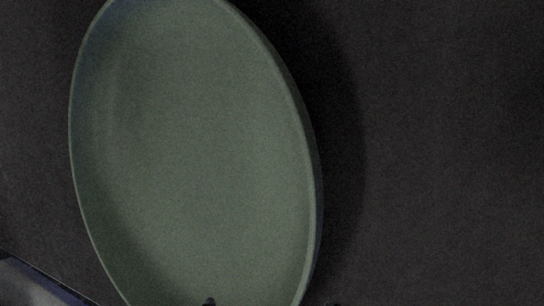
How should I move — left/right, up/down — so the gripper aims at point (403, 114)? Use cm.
right by 5.2 cm, then up by 4.5 cm
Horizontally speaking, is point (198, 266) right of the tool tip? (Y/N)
N
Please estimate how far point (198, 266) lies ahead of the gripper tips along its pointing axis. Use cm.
14.2 cm
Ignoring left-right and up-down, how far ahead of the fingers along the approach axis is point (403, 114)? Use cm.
6.7 cm
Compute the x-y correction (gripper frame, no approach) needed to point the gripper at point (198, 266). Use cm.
left by 4.1 cm, then down by 5.7 cm
